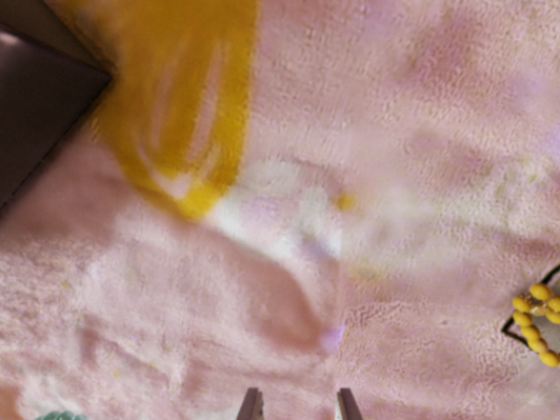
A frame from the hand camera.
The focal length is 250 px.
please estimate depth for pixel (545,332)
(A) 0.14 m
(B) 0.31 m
A
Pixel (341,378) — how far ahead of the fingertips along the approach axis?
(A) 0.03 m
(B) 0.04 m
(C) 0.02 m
B
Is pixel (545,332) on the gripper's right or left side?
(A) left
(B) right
B
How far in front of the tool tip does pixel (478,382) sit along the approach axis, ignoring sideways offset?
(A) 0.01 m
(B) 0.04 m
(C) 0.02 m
B
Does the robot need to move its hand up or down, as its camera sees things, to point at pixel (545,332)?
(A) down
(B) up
B
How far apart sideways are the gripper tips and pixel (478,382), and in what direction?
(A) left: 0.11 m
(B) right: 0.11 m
B
